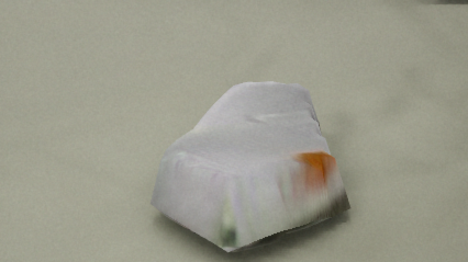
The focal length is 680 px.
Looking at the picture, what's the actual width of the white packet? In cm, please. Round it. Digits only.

6

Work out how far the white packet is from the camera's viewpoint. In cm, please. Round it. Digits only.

20

